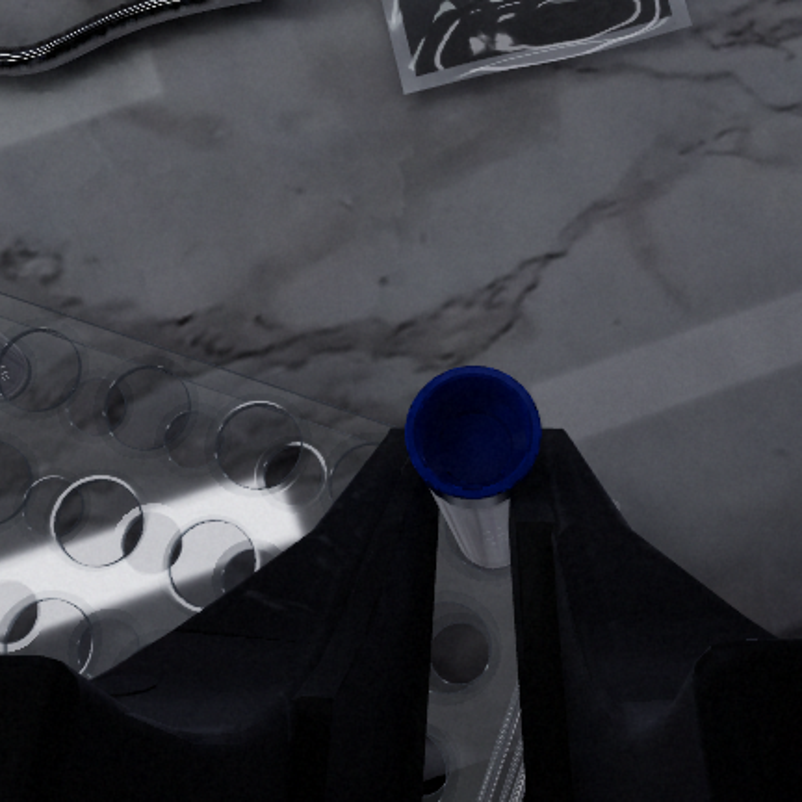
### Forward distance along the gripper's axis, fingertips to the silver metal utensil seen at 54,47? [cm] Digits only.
11.1

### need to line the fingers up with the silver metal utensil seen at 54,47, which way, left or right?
left

